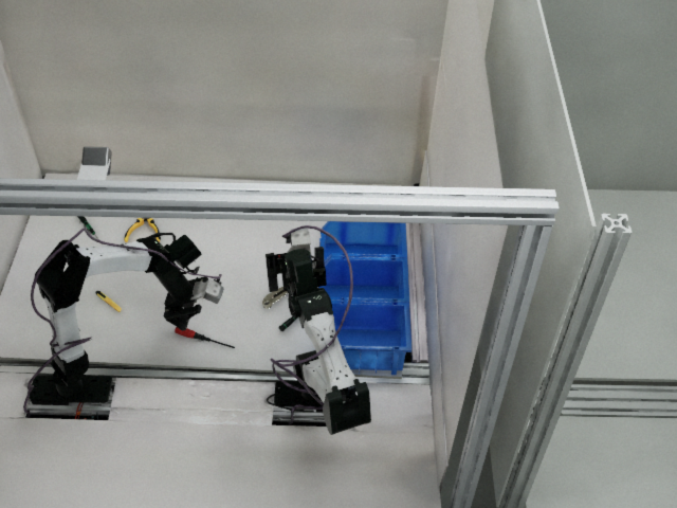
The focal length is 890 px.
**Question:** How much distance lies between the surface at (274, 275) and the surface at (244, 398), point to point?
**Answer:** 1.1 feet

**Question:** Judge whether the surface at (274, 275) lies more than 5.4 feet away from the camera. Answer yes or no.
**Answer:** yes

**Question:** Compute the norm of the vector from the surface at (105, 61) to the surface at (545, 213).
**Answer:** 5.1 feet

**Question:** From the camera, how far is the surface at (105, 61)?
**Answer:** 8.1 feet

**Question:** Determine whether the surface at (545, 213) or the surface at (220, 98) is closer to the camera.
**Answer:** the surface at (545, 213)

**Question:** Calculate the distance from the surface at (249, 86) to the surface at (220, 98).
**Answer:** 0.3 feet

